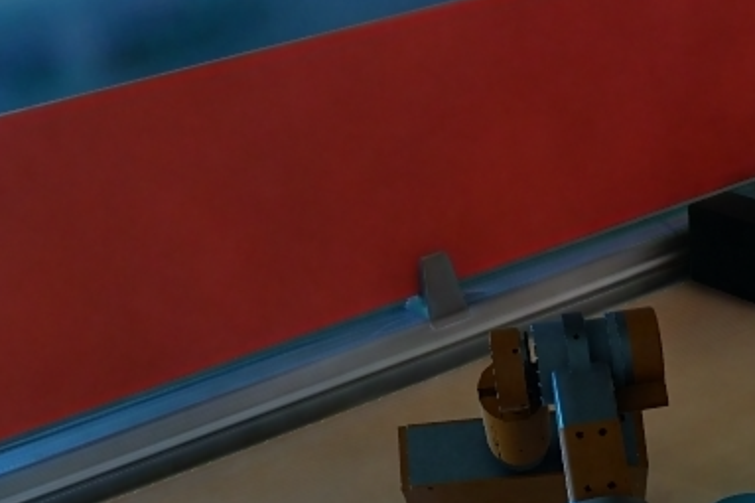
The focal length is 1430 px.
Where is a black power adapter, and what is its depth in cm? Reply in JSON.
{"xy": [736, 255], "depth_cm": 164.3}
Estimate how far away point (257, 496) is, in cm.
139.5
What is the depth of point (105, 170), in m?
1.365
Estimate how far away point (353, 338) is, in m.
1.575
